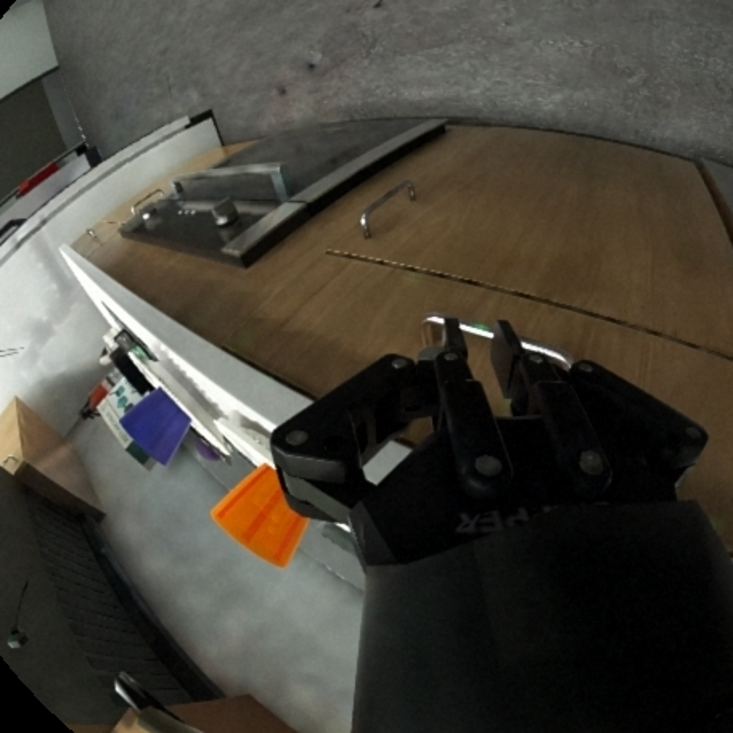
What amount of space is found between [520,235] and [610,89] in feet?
1.973

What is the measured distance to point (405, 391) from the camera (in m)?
0.120

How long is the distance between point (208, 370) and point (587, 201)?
1.507ft

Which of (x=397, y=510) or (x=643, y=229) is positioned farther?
(x=643, y=229)

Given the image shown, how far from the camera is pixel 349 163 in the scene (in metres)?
0.524

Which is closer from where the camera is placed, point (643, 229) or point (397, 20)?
point (643, 229)

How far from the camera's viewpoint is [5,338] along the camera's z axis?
86.2 cm

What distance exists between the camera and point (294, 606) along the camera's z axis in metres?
0.692

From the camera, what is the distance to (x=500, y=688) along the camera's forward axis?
0.024 metres

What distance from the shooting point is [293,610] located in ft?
2.255

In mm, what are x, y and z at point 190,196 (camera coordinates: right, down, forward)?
(-391, -351, 648)

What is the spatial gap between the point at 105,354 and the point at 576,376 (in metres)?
1.209

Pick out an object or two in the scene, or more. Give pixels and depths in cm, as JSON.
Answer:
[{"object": "oven door", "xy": [330, 164], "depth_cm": 54.2}, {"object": "blue plastic cup", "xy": [161, 431], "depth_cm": 35.0}, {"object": "cabinet door", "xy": [651, 225], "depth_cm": 29.5}]

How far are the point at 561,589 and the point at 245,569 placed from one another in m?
0.947

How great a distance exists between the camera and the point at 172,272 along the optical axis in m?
0.465

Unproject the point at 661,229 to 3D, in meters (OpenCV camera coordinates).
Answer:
(0.337, -0.154, 0.288)

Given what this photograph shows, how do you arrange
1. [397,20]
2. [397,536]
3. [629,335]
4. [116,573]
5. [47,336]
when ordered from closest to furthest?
[397,536] < [629,335] < [397,20] < [116,573] < [47,336]

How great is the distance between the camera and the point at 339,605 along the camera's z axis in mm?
679
